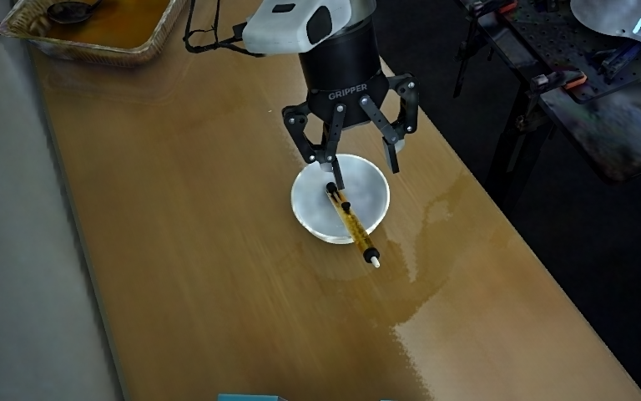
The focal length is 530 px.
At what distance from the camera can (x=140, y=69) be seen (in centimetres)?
92.5

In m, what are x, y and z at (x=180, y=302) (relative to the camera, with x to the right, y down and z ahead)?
(-0.185, 0.134, 0.704)

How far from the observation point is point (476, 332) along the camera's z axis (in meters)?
0.65

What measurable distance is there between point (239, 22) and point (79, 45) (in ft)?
0.90

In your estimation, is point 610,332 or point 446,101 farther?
point 446,101

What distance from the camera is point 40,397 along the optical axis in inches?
19.30

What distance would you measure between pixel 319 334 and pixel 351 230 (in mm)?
140

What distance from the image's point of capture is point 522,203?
5.358ft

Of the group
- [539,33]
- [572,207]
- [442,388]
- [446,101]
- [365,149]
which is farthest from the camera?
[446,101]

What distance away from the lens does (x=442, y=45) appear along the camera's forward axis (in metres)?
1.99

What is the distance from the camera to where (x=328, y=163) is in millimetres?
566

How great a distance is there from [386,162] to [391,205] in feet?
0.24

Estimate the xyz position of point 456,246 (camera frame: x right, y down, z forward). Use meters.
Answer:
(0.182, 0.062, 0.712)

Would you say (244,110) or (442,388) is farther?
(244,110)

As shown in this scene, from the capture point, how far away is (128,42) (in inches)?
37.56

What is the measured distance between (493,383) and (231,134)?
514mm

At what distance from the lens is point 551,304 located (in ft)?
2.17
